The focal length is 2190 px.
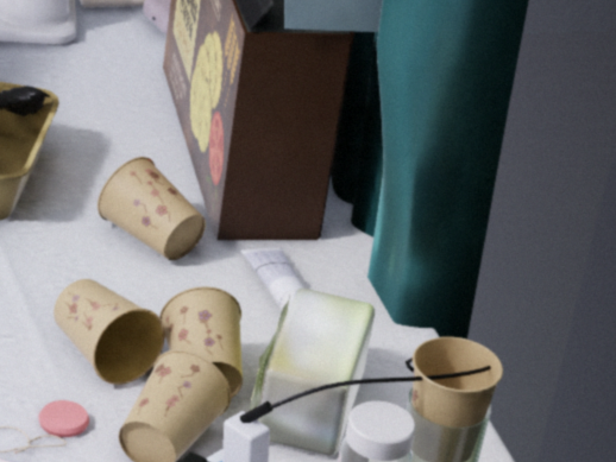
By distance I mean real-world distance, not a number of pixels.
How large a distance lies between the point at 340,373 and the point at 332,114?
0.32 metres

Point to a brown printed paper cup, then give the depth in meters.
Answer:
[168, 402], 1.746 meters

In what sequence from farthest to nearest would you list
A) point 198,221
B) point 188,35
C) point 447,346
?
point 188,35 → point 198,221 → point 447,346

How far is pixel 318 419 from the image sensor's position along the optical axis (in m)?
1.78

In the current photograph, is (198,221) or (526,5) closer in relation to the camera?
(526,5)

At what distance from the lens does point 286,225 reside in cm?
206.2

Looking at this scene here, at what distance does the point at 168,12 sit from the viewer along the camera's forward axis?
7.783 feet

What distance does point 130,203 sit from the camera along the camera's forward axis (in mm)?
2002

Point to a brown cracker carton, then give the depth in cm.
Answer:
(225,13), 201.2 cm

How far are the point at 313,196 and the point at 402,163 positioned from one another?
0.527 feet

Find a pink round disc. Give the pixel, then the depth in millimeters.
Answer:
(76, 422), 1786 millimeters

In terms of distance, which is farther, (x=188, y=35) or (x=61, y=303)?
(x=188, y=35)

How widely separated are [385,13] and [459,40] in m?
0.07

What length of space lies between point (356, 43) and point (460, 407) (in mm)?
507

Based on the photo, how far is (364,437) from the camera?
1654mm

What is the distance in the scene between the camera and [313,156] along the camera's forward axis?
79.71 inches

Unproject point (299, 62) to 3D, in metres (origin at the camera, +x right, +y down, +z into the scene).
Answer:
(-0.008, -0.152, 1.965)

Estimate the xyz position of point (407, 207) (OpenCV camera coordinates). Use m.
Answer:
(0.087, -0.021, 1.926)

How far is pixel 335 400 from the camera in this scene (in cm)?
176.9

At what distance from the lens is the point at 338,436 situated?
5.876ft
